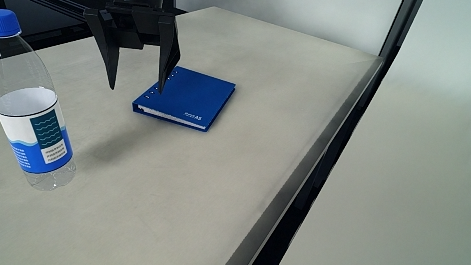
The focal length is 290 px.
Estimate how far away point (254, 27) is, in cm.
108.5
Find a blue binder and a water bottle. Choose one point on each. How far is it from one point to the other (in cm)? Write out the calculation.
Blue binder: at (185, 87), depth ~ 62.9 cm
Water bottle: at (32, 87), depth ~ 31.1 cm
Gap in the image plane ~ 12.2 cm
Depth gap = 62.9 - 31.1 = 31.8 cm
Distance = sqrt(gap in the image plane**2 + depth gap**2) = sqrt(12.2**2 + 31.8**2) = 34.1 cm
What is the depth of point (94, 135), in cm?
49.7
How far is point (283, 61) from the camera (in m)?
0.859
